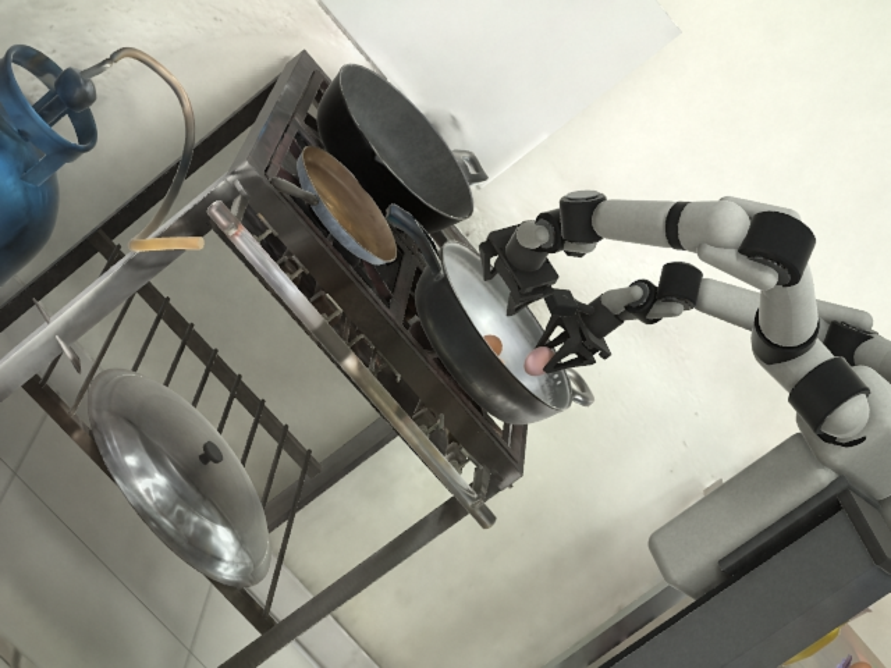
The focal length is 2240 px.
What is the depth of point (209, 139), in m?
3.960
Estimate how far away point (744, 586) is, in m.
3.129
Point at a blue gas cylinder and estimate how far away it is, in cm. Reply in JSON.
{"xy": [41, 156], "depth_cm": 379.8}
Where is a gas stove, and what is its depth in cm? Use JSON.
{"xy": [297, 71], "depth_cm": 377.1}
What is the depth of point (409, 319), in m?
3.683
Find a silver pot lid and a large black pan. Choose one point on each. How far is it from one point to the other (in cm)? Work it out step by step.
Silver pot lid: pixel (153, 451), depth ≈ 352.4 cm
Large black pan: pixel (423, 167), depth ≈ 381.6 cm
Gap across the image ≈ 63.2 cm
Depth gap = 381.6 − 352.4 = 29.2 cm
Distance = √(gap across the image² + depth gap²) = √(63.2² + 29.2²) = 69.6 cm
